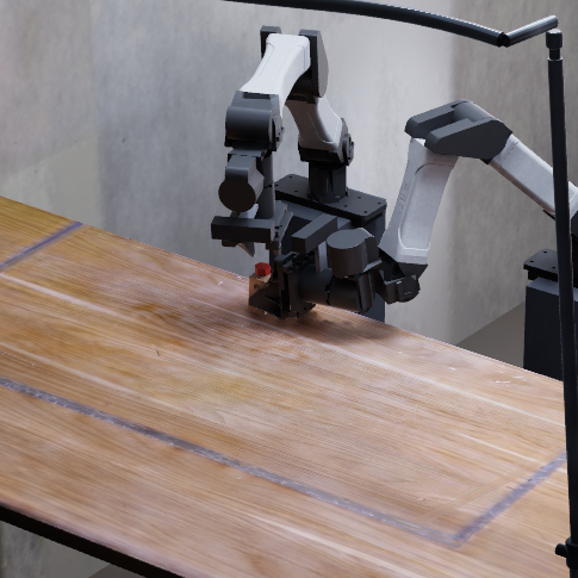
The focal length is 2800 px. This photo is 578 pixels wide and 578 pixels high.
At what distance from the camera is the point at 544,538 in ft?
12.21

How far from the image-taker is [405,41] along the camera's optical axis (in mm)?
5598

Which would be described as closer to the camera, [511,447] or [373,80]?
[511,447]

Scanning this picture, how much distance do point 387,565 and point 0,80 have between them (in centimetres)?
138.2

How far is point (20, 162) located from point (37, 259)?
1.136ft

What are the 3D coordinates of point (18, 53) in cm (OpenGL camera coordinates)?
(-45.2, 39.5, -469.8)

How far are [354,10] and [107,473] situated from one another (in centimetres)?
112.4

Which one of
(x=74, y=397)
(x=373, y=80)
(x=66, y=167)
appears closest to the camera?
(x=74, y=397)

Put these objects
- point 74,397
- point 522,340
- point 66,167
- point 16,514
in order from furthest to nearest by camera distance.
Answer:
point 522,340, point 66,167, point 74,397, point 16,514

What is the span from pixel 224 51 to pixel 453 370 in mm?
1201

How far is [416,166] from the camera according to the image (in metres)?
4.15

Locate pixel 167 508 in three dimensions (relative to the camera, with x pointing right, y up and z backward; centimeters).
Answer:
(-16.5, -29.7, -379.7)

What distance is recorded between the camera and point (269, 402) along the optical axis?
4.06 metres

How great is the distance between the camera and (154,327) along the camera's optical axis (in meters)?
4.27

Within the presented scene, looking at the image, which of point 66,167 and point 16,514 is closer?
point 16,514

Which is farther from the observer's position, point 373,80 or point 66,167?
point 373,80

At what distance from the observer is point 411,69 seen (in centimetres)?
564.2

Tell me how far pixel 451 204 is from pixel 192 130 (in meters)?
0.93

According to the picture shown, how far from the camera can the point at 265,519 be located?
377.0 cm

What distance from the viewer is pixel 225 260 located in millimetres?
5318

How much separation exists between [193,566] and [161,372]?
53.5 centimetres

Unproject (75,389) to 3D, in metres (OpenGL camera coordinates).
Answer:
(-0.311, -0.146, -4.096)

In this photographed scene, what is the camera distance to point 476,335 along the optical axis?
610.2 centimetres
